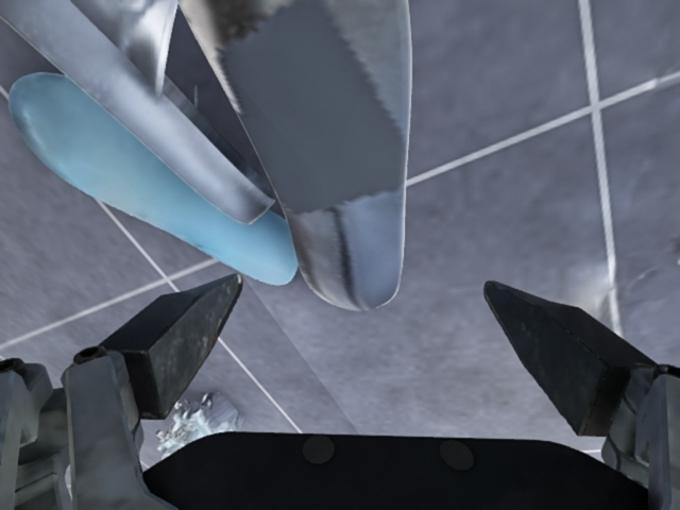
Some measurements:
Input: Which one's closer to my fingers, the slide sandal @ (313, 113) or the spot at pixel (32, 18)?
Output: The slide sandal @ (313, 113).
Input: aim check on the spot at pixel (275, 187), tolerance 0.99 in
Output: Nope.
Input: Tell me the horizontal and vertical moves to align the end effector with the spot at pixel (258, 62).
Output: 1.9 in to the left and 3.5 in up.
Input: Along the approach axis only, how far from the fingertips to the spot at pixel (275, 187)?
Output: ~2.8 in.
Input: How far ahead of the fingertips, in the direction they point, is the spot at pixel (258, 62)?
Output: ~1.5 in.
